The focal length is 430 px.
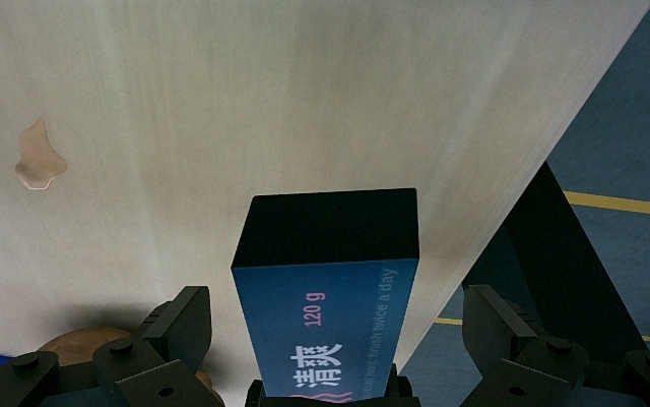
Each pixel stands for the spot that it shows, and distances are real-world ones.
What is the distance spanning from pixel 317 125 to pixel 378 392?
0.139 metres

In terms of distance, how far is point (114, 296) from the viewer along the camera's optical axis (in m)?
0.369

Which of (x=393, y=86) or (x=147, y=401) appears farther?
(x=393, y=86)

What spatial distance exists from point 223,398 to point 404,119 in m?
0.455

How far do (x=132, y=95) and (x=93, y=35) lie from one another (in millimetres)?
33

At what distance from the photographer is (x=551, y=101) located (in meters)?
0.228

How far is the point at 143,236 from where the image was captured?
31.0 centimetres

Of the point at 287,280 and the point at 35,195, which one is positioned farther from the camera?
the point at 35,195

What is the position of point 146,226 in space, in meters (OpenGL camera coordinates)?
(-0.126, -0.016, -0.302)

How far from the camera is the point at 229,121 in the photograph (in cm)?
23.8

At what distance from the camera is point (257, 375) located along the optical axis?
490mm

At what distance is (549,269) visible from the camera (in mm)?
577

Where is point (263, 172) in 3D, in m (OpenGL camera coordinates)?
(-0.038, 0.019, -0.265)

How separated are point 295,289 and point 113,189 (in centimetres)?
19.9

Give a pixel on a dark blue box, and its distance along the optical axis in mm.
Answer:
(310, 255), 120 mm

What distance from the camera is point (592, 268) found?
1.966ft

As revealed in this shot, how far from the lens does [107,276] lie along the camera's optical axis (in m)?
0.347
